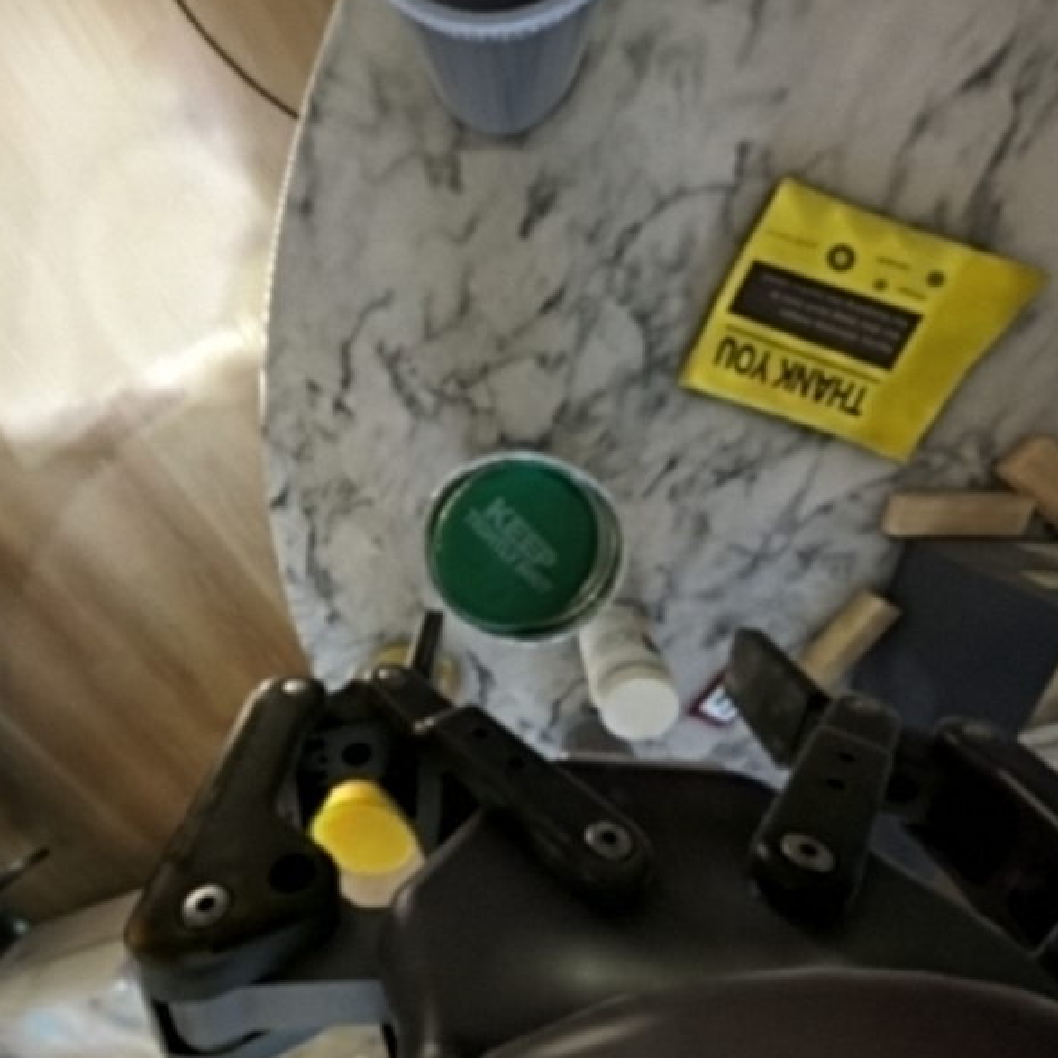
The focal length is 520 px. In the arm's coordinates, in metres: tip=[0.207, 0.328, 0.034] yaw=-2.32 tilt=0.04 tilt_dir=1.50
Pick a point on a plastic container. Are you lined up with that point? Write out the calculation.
Plastic container: at (525, 51)
Spot straight below the gripper: (557, 538)
Error right in the picture: about -0.032 m
Error up in the picture: about 0.179 m
Picture right, in the arm's axes = (cos(yaw), sin(yaw)) = (cos(-2.32), sin(-2.32)) = (-0.681, -0.732)
Picture up, in the arm's axes = (-sin(yaw), cos(yaw)) = (0.732, -0.681)
Move = error right * picture right + error up * picture up = -0.032 * (-0.681, -0.732) + 0.179 * (0.732, -0.681) = (0.153, -0.098) m
Target = tip + move = (0.207, 0.328) + (0.153, -0.098) = (0.360, 0.230) m
Distance to move = sqrt(0.153^2 + (-0.098)^2) = 0.182 m
Lined up (within 0.02 m)? 0.182 >= 0.02, so no
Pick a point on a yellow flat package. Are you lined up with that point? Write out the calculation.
Yellow flat package: at (844, 355)
Spot straight below the gripper: (557, 538)
Error right in the picture: about 0.155 m
Error up in the picture: about 0.089 m
Picture right, in the arm's axes = (cos(yaw), sin(yaw)) = (cos(-2.32), sin(-2.32)) = (-0.681, -0.732)
Picture up, in the arm's axes = (-sin(yaw), cos(yaw)) = (0.732, -0.681)
Move = error right * picture right + error up * picture up = 0.155 * (-0.681, -0.732) + 0.089 * (0.732, -0.681) = (-0.040, -0.174) m
Target = tip + move = (0.207, 0.328) + (-0.040, -0.174) = (0.167, 0.154) m
Distance to move = sqrt((-0.040)^2 + (-0.174)^2) = 0.179 m
Lined up (within 0.02 m)? 0.179 >= 0.02, so no
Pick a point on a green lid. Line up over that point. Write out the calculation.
Green lid: at (519, 514)
Spot straight below the gripper: (557, 538)
Error right in the picture: about -0.019 m
Error up in the picture: about 0.012 m
Picture right, in the arm's axes = (cos(yaw), sin(yaw)) = (cos(-2.32), sin(-2.32)) = (-0.681, -0.732)
Picture up, in the arm's axes = (-sin(yaw), cos(yaw)) = (0.732, -0.681)
Move = error right * picture right + error up * picture up = -0.019 * (-0.681, -0.732) + 0.012 * (0.732, -0.681) = (0.022, 0.006) m
Target = tip + move = (0.207, 0.328) + (0.022, 0.006) = (0.229, 0.334) m
Distance to move = sqrt(0.022^2 + 0.006^2) = 0.023 m
Lined up before moving (within 0.02 m)? 0.023 >= 0.02, so no
